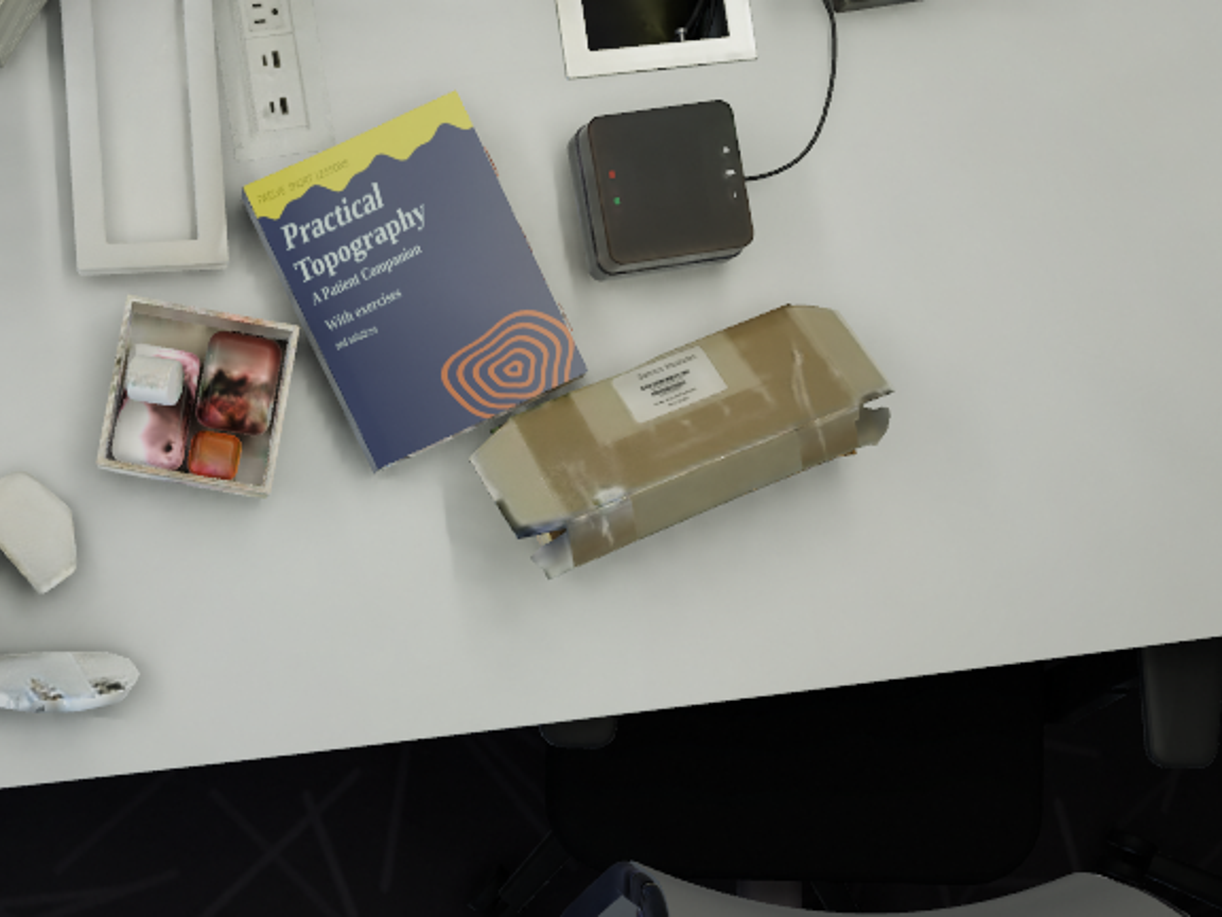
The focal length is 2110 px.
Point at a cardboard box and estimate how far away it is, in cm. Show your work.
Pixel: (794, 408)
Endpoints: (498, 511), (873, 356)
Span in the image = sqrt((873 - 498)**2 + (511 - 356)**2) = 406 px
Real span ~ 31.5 cm
Depth = focal length * real span / span in the image = 2110 * 31.5 / 406 = 163.7 cm
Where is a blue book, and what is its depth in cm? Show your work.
Pixel: (399, 221)
Endpoints: (348, 140), (483, 424)
Span in the image = sqrt((483 - 348)**2 + (424 - 140)**2) = 314 px
Real span ~ 24.0 cm
Depth = focal length * real span / span in the image = 2110 * 24.0 / 314 = 161.3 cm
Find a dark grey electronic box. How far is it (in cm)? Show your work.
Pixel: (635, 181)
Endpoints: (577, 204), (744, 176)
Span in the image = sqrt((744 - 577)**2 + (204 - 176)**2) = 169 px
Real span ~ 13.2 cm
Depth = focal length * real span / span in the image = 2110 * 13.2 / 169 = 164.8 cm
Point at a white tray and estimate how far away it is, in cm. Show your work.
Pixel: (136, 119)
Endpoints: (70, 139), (220, 129)
Span in the image = sqrt((220 - 70)**2 + (139 - 129)**2) = 150 px
Real span ~ 11.4 cm
Depth = focal length * real span / span in the image = 2110 * 11.4 / 150 = 160.4 cm
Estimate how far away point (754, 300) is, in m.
1.70
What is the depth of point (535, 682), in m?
1.65
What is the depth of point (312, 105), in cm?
165.8
